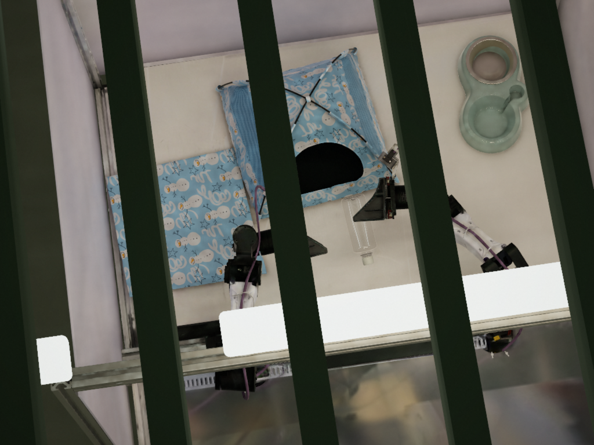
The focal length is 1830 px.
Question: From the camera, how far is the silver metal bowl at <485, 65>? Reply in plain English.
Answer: Roughly 15.6 feet from the viewpoint.

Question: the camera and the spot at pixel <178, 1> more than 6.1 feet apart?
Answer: yes

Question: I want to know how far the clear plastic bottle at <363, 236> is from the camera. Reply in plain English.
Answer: Close to 14.2 feet.

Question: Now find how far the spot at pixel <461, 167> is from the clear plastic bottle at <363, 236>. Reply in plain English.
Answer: My estimate is 1.5 feet.

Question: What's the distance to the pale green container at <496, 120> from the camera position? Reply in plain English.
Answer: About 15.4 feet.

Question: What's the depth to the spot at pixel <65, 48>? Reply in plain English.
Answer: Close to 14.0 feet.

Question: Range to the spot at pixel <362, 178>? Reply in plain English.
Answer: That's 15.1 feet.

